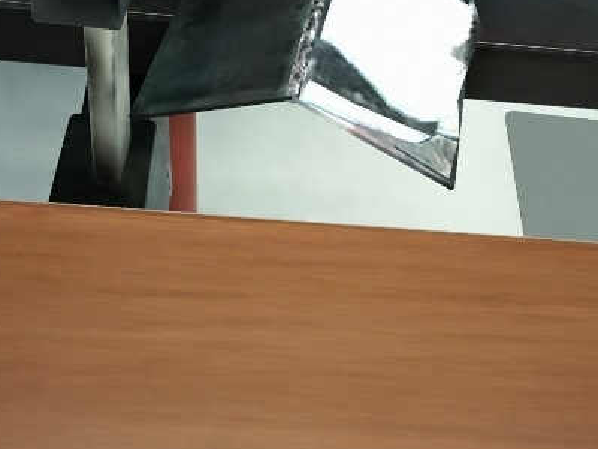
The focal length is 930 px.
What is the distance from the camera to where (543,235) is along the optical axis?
3.746 feet

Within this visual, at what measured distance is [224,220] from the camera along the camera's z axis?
0.113m

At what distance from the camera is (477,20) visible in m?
0.198

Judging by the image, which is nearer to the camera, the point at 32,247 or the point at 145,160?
the point at 32,247

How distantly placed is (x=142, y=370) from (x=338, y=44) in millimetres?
91

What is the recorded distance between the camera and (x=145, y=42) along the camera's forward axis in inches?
7.91

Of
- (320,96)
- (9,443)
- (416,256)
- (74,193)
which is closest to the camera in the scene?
(9,443)

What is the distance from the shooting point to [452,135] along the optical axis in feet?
0.569

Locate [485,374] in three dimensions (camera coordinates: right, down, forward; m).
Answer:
(0.020, 0.016, 0.102)

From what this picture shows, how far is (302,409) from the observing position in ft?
0.318

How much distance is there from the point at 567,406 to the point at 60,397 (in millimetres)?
53

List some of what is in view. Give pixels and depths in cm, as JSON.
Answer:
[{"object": "black angled strip", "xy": [368, 20], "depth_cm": 17.9}]

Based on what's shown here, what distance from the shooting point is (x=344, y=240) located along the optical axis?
11.3cm

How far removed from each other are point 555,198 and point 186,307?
113.7 centimetres

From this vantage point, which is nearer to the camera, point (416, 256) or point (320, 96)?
point (416, 256)

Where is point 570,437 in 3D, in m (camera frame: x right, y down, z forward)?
(0.028, 0.022, 0.098)

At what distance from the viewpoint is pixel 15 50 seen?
203 millimetres
